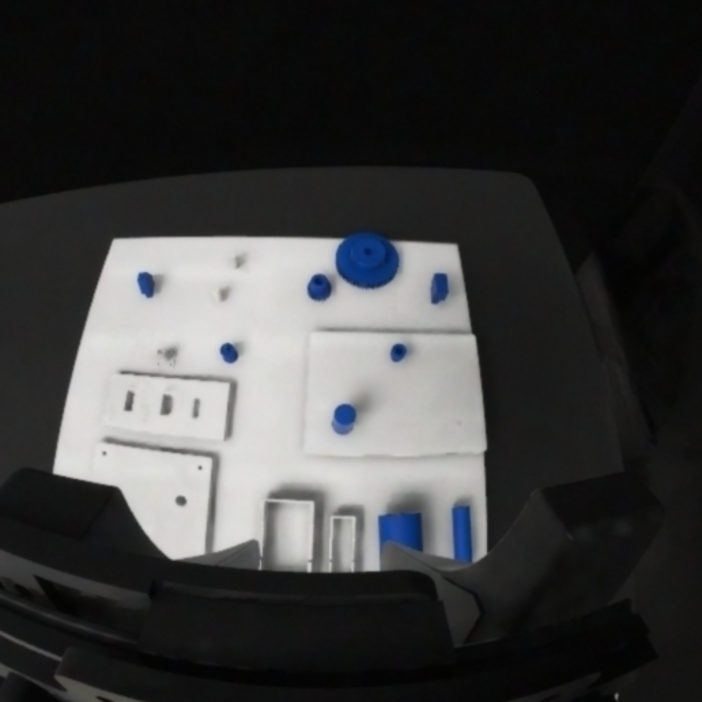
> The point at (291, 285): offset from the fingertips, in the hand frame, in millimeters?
29 to the left, 37 up, 275 forward
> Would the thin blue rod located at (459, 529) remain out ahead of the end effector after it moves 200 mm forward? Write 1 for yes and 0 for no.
0
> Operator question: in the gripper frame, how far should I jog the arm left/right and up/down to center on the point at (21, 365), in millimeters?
324 to the left, 34 down
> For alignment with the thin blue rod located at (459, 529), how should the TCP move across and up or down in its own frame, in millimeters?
107 to the right, 114 down
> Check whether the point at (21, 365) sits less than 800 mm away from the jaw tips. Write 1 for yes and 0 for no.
1
